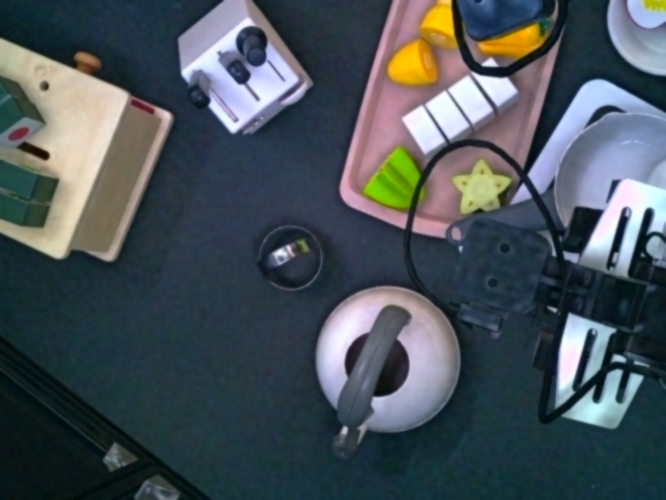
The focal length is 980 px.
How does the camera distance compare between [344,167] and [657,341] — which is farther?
[344,167]

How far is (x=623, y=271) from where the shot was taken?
1.947ft

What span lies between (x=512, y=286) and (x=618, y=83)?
0.347 m

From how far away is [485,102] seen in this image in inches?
31.76

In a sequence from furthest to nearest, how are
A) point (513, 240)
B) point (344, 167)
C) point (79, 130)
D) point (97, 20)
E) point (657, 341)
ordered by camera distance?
1. point (97, 20)
2. point (344, 167)
3. point (79, 130)
4. point (513, 240)
5. point (657, 341)

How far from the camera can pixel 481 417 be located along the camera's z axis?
0.837 metres

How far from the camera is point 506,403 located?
2.734 ft

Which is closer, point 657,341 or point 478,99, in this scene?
point 657,341

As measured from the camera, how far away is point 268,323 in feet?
2.880

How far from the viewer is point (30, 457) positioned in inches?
31.67

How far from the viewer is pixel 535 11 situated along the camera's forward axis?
536mm

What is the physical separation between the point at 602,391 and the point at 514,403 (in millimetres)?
237

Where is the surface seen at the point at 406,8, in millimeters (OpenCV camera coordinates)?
(65, -213, 859)

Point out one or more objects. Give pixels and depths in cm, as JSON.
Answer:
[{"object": "white kettle", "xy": [403, 358], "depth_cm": 84.9}, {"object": "beige block", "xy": [120, 127], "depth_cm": 80.0}, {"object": "green half star fruit", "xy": [401, 188], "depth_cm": 81.6}, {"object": "dark sushi roll", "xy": [20, 121], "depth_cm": 77.3}]

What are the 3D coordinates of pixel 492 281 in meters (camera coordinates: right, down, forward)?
(0.091, 0.018, 0.552)

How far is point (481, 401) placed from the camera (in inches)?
32.98

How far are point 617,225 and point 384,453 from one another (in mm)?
349

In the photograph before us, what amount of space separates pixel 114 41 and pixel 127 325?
26.7 cm
